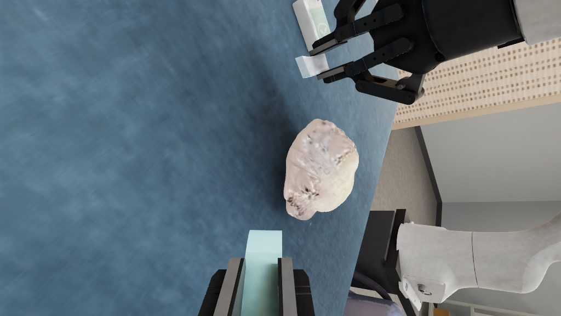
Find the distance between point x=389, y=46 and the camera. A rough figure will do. 0.24 metres.
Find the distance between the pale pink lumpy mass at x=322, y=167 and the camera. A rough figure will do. 0.30 metres.
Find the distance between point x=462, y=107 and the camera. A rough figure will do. 1.18 metres.
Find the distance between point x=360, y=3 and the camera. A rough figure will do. 0.27 metres.
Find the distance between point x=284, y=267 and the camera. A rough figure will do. 0.13 metres.
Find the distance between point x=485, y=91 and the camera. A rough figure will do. 1.10 metres.
